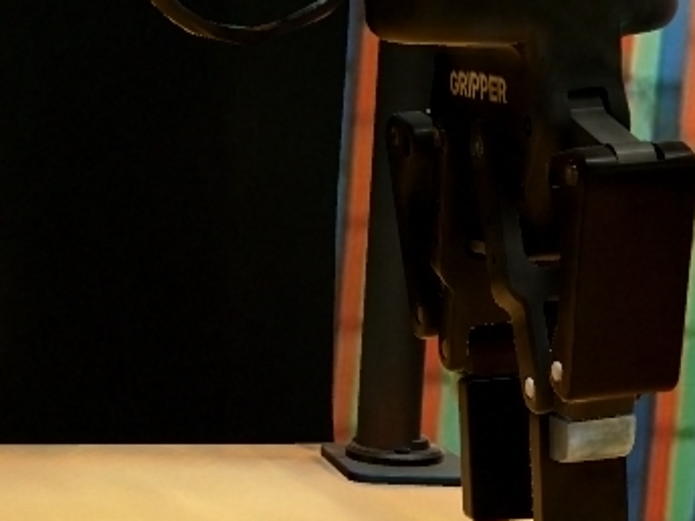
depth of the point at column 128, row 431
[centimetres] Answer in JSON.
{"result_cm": 104.5}
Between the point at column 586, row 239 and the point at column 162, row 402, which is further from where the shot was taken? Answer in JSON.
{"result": "point at column 162, row 402"}
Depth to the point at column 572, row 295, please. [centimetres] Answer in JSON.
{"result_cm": 59.3}
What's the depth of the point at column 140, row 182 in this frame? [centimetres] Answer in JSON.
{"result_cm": 103.5}
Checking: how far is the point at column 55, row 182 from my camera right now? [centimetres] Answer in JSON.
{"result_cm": 102.4}
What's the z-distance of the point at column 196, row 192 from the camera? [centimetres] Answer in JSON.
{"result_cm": 104.2}
